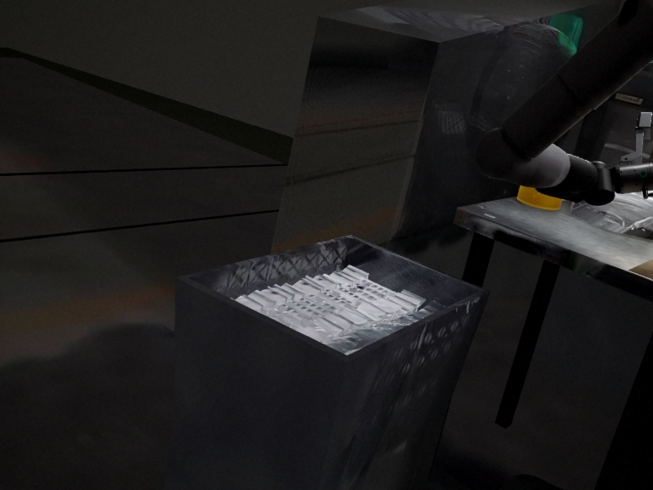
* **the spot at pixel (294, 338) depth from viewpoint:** 1.22 m
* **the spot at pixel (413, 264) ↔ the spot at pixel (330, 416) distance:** 0.58 m
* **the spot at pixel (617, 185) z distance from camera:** 1.43 m
